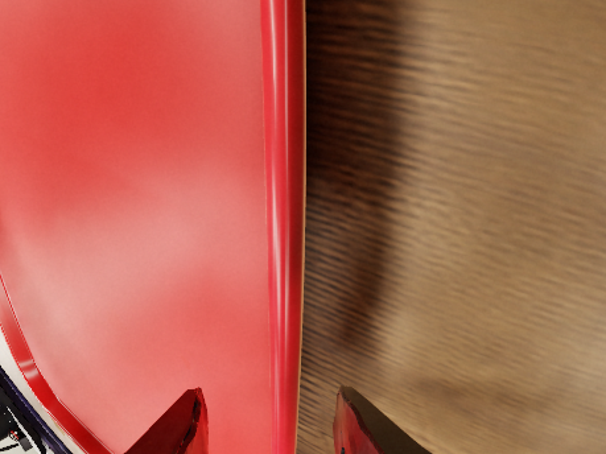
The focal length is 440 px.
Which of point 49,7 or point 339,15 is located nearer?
point 339,15

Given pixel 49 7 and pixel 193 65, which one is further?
pixel 49 7

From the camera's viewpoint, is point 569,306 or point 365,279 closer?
point 569,306

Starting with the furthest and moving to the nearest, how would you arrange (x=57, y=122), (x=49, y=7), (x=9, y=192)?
1. (x=9, y=192)
2. (x=57, y=122)
3. (x=49, y=7)

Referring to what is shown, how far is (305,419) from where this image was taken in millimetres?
129

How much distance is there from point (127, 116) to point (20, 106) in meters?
0.086

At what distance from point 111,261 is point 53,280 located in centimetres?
8.1

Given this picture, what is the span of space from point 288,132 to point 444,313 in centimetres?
5.0

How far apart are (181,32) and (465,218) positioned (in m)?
0.075

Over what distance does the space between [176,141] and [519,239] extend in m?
0.084

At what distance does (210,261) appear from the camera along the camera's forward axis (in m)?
0.120

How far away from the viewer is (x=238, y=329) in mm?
125

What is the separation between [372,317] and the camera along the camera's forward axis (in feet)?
0.325

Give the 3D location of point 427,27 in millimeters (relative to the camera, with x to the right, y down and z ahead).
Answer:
(22, -34, 68)

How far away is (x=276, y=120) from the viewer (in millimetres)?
70

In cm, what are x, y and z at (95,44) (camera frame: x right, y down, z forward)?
(-6.1, -5.5, 11.3)

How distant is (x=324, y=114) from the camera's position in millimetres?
86

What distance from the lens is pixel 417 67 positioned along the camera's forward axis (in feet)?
0.235

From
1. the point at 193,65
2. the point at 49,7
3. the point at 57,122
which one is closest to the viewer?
the point at 193,65

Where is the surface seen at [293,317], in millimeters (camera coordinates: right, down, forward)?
(-2, 18, 88)

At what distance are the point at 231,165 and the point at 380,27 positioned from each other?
48mm

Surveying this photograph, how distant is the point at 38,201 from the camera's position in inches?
7.10

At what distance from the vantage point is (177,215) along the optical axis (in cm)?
12.1
